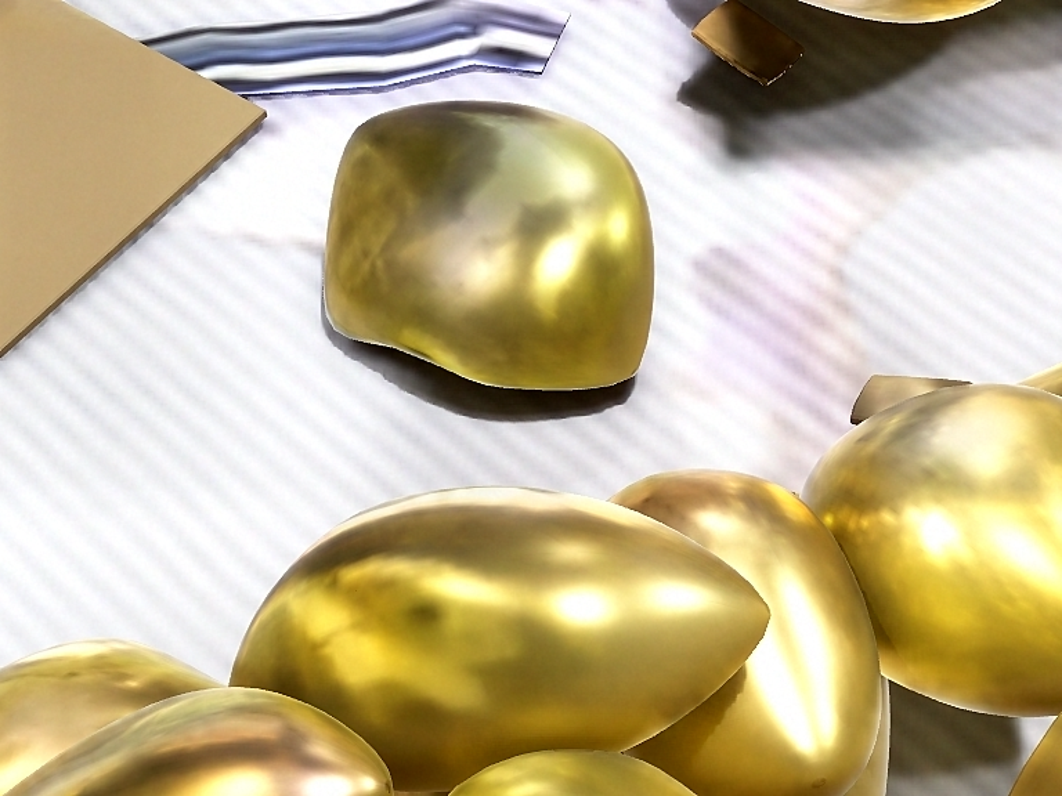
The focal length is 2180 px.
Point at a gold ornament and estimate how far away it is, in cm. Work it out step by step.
Pixel: (472, 239)
Edges: (326, 232), (653, 255)
Size in the image = √((653 - 326)² + (255 - 232)²) = 328 px
Actual size ≈ 7.5 cm
Depth = focal length × actual size / size in the image = 2180 × 7.5 / 328 = 49.8 cm
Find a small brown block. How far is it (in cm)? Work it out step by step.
Pixel: (748, 32)
Edges: (708, 13), (787, 70)
Size in the image = √((787 - 708)² + (70 - 13)²) = 97 px
Actual size ≈ 2.3 cm
Depth = focal length × actual size / size in the image = 2180 × 2.3 / 97 = 51.7 cm
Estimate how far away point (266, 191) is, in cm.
51.5
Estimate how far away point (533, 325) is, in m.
0.456
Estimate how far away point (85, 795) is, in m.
0.305
